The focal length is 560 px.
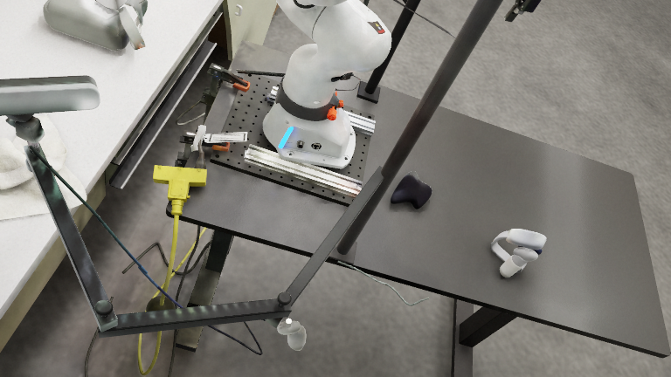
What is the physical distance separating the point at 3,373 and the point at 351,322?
109.2 cm

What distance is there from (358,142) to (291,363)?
0.868m

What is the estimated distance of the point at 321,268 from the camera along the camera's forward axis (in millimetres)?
2105

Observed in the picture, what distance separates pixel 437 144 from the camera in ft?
4.899

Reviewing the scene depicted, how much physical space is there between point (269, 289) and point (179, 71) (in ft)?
2.986

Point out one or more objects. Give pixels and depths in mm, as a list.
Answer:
- warning tag [225,138]: 1221 mm
- white electronic gadget [530,244]: 1234 mm
- power splitter [176,192]: 1143 mm

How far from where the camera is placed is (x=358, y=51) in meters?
1.003

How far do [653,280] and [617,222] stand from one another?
0.571 feet

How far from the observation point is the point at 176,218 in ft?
3.747

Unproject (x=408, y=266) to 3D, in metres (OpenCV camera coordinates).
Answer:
(0.162, 0.174, 1.246)

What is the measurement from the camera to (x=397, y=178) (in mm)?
1383

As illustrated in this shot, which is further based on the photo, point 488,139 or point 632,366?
point 632,366

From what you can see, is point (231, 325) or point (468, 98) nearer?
point (231, 325)

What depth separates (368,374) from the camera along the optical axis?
1924 mm

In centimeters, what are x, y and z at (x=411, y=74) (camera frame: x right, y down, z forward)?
(39.6, -59.1, 290.5)

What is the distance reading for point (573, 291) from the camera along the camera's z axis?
1348 millimetres

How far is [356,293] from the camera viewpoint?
2.088 metres

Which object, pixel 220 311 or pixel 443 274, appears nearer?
pixel 220 311
